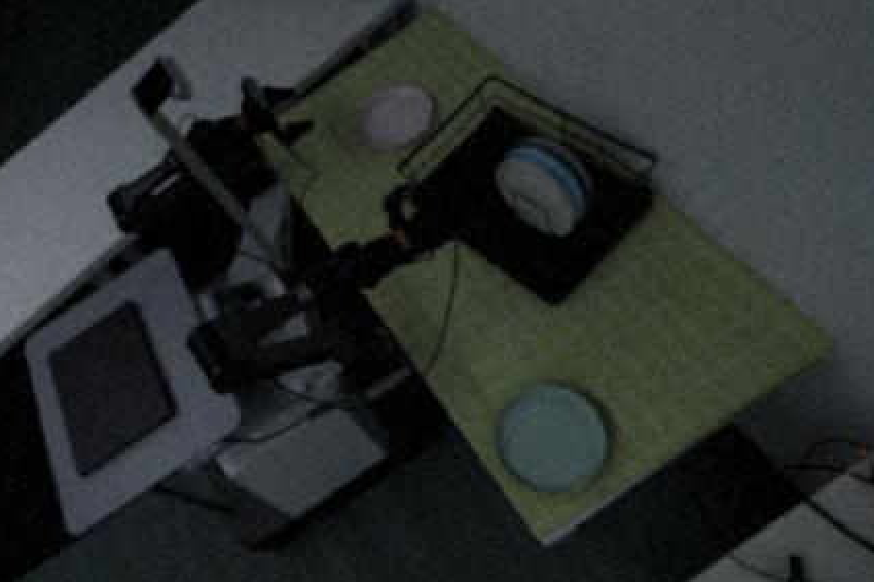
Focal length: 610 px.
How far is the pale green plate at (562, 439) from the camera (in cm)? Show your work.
True span ≈ 18.3 cm
Edge pixels: (494, 439), (604, 439)
Span in pixels = 604 - 494 = 110 px
Distance from the camera = focal length · true span / span in pixels = 610 · 18.3 / 110 = 101.5 cm
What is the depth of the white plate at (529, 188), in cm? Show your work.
True span ≈ 18.3 cm
Edge pixels: (501, 162), (569, 230)
Span in pixels = √((569 - 501)² + (230 - 162)²) = 96 px
Distance from the camera = focal length · true span / span in pixels = 610 · 18.3 / 96 = 116.3 cm
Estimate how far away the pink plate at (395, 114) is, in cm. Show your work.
True span ≈ 17.6 cm
Edge pixels: (359, 117), (429, 117)
Span in pixels = 429 - 359 = 70 px
Distance from the camera = focal length · true span / span in pixels = 610 · 17.6 / 70 = 153.4 cm
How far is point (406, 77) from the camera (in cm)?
154.4
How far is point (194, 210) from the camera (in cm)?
261.6
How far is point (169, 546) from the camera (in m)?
2.002
